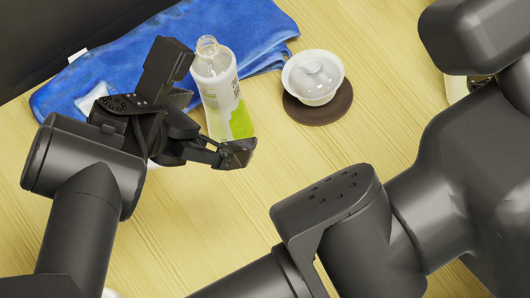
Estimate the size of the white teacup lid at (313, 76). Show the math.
Actual size ≈ 7.2 cm
Endpoints: (288, 76), (340, 76)
Size in the image = 340 - 288 = 52 px
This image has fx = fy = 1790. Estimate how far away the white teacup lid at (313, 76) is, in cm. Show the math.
Distance = focal length * actual size / size in the image = 1790 * 7.2 / 52 = 247.8 cm
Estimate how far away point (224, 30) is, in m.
2.58
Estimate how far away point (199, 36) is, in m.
2.58
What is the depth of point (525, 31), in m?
1.70
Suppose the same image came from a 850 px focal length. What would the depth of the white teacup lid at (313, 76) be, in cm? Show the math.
Distance = focal length * actual size / size in the image = 850 * 7.2 / 52 = 117.7 cm
